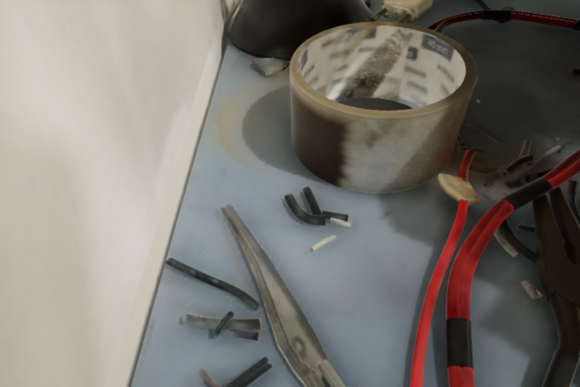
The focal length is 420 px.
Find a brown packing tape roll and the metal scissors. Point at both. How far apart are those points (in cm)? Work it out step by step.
Brown packing tape roll: at (368, 59), depth ≈ 23.9 cm
Metal scissors: at (307, 365), depth ≈ 14.7 cm
Difference in the image plane ≈ 14.5 cm
Depth difference = 23.9 − 14.7 = 9.2 cm
Distance = √(difference in the image plane² + depth difference²) = √(14.5² + 9.2²) = 17.2 cm
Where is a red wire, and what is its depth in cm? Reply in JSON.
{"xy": [463, 191], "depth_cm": 18.7}
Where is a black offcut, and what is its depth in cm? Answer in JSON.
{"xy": [235, 290], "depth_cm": 17.1}
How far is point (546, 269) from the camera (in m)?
0.16
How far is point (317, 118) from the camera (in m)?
0.19
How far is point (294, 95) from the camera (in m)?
0.20
